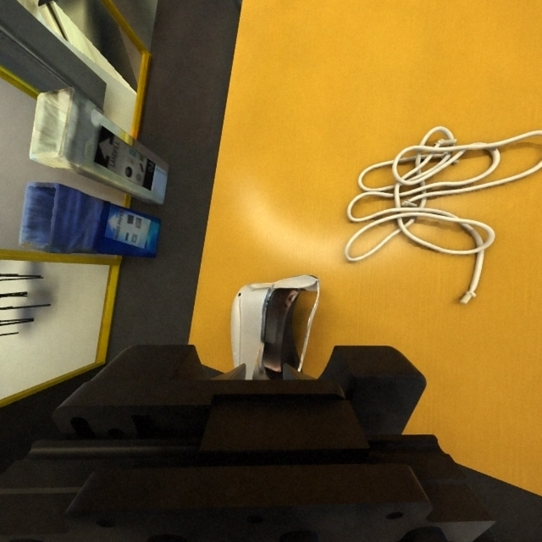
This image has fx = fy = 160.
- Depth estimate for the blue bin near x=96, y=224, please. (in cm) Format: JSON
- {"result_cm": 116}
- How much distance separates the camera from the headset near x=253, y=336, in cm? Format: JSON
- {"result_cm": 23}
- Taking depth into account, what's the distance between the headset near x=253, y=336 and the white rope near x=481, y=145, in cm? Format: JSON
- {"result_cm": 45}
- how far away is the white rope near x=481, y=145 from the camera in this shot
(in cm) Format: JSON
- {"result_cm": 24}
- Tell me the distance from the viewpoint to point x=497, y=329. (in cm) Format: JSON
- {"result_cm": 24}
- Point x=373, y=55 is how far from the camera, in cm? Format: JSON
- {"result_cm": 30}
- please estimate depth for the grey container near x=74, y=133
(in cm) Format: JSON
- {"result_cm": 98}
